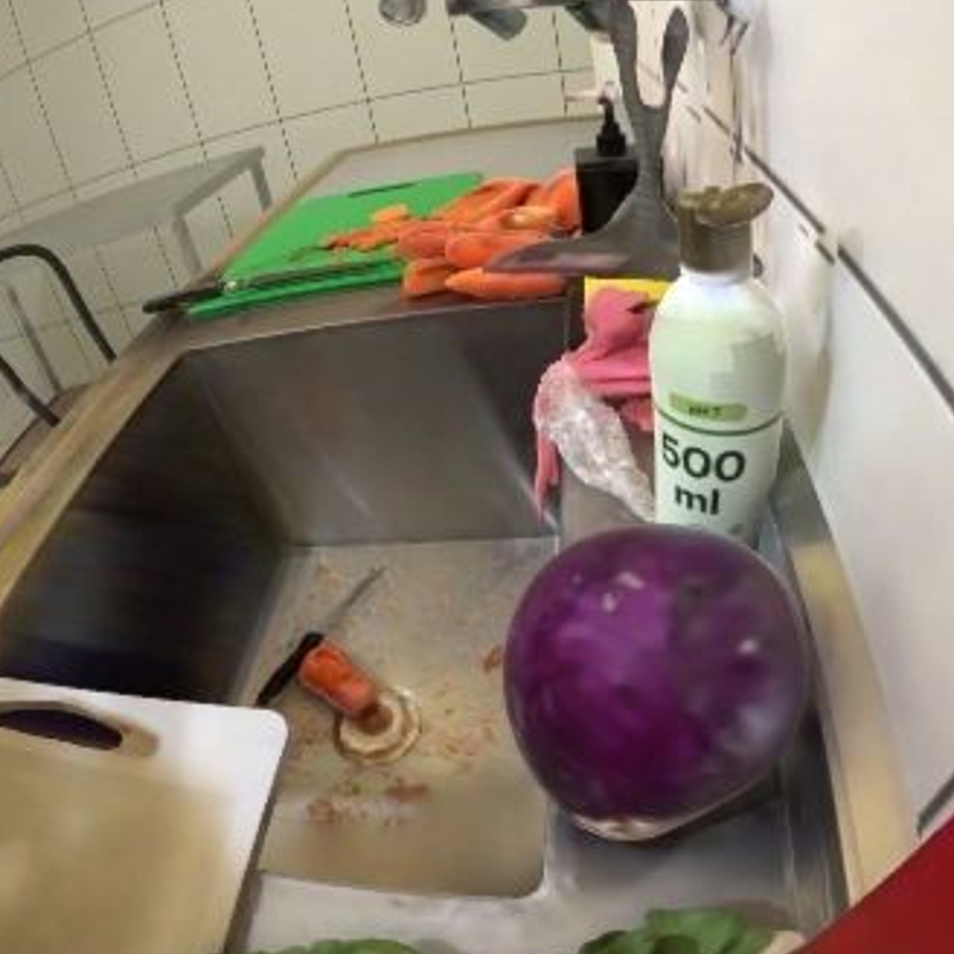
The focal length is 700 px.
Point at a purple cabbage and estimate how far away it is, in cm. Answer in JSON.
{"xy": [708, 650], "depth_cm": 20.1}
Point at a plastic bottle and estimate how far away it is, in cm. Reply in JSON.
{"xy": [696, 484], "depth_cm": 27.6}
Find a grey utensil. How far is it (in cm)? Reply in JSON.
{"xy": [635, 222], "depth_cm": 31.1}
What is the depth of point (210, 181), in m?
1.545
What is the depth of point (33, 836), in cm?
27.3
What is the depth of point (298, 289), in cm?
71.7
